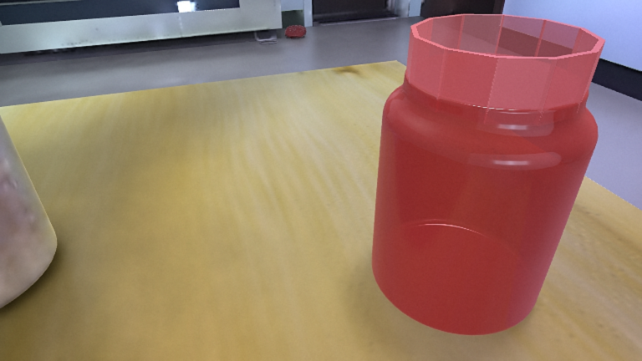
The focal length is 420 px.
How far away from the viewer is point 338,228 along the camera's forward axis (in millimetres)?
176

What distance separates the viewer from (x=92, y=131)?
0.258 meters

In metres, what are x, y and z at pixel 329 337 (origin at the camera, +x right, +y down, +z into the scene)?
(0.003, 0.049, 0.132)

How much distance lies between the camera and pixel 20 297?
0.147 metres

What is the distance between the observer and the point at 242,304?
14.3cm

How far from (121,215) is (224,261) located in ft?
0.196

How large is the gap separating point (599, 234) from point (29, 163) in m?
0.278

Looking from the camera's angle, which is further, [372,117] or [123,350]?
[372,117]

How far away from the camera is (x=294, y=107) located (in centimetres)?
28.6

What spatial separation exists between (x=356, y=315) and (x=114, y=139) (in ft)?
0.611

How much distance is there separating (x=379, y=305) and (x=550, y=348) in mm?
53

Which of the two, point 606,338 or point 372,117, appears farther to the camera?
point 372,117

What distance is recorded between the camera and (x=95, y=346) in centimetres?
13.0

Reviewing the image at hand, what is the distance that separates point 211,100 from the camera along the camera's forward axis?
0.298m

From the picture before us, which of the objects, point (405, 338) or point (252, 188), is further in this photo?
point (252, 188)

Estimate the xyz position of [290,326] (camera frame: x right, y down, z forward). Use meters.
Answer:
(-0.010, 0.047, 0.135)

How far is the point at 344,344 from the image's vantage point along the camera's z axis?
0.424 feet
